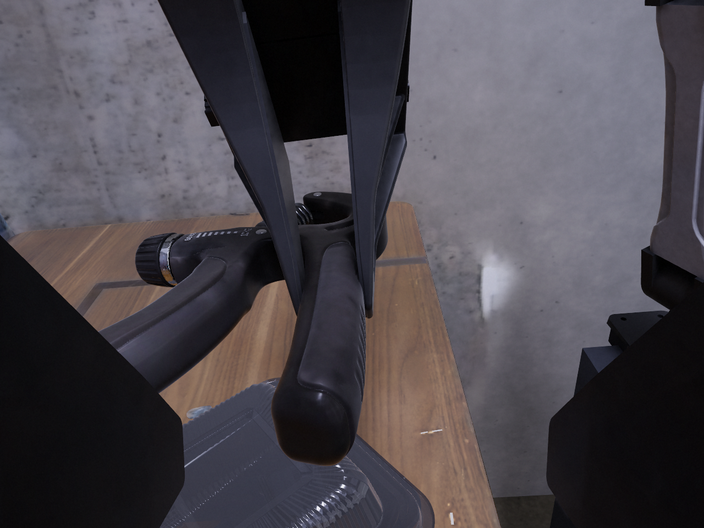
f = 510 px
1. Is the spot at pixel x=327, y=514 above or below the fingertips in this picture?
below
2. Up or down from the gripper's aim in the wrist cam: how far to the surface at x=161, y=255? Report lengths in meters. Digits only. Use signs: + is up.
0.02
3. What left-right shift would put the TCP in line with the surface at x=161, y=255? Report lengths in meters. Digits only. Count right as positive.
-0.08
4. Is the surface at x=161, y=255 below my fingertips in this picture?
no
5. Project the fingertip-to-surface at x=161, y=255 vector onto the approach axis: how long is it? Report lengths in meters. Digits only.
0.12
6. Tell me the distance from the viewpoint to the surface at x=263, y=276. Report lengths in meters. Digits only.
0.20
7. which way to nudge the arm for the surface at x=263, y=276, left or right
left
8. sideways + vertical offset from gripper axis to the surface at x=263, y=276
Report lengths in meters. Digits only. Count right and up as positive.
(-0.04, 0.01)
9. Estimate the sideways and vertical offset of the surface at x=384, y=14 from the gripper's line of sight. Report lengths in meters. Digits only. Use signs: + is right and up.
(0.01, 0.09)
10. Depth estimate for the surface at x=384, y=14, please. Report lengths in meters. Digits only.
0.13
